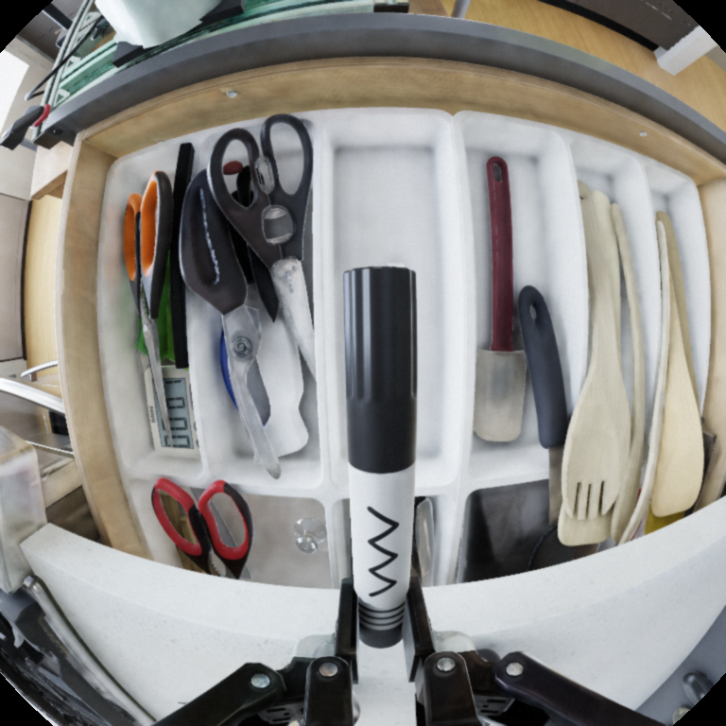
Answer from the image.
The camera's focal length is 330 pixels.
Query: How far away from the viewer does the dark handled turner located at 542,355 sit?
Result: about 21.4cm
Query: How far away from the viewer does the wooden turner located at 688,472 sit?
Result: about 18.1cm
Query: How far away from the viewer does the dark red handled spatula located at 493,407 sit?
Result: about 24.4cm
Query: How far away from the viewer does the wooden fork located at 608,455 sit?
Result: about 19.9cm
Query: How far away from the viewer does the black-and-white marker located at 385,550 sit?
Result: about 8.6cm
Query: How far away from the viewer does the black handled scissors located at 215,257 sit?
Result: about 19.2cm
Query: Is the camera more than 10cm away from point 394,193?
Result: yep
